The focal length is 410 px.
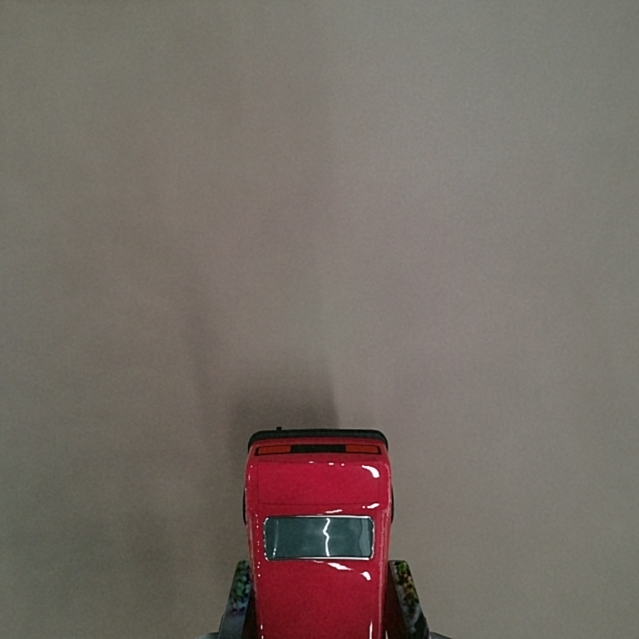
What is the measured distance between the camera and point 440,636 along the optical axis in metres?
0.110

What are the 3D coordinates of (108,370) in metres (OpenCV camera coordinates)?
(-0.096, 0.023, 0.188)

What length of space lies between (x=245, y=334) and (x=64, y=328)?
0.268 feet

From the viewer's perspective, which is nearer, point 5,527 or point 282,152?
point 282,152

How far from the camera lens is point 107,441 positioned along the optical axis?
0.632 feet

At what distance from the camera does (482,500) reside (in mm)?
192

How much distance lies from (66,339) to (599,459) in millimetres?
249

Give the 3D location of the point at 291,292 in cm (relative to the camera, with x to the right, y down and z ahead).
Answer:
(-1.2, -1.2, 18.1)

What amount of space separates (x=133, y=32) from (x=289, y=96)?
68mm

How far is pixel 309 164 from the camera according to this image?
0.568ft

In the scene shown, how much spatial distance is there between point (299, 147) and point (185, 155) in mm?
48

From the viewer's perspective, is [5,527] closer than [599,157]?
No

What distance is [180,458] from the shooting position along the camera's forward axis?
19.3cm

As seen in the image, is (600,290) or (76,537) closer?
(600,290)

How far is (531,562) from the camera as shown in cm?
19.6

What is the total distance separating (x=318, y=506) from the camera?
0.388 ft

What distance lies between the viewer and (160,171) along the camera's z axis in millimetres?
175
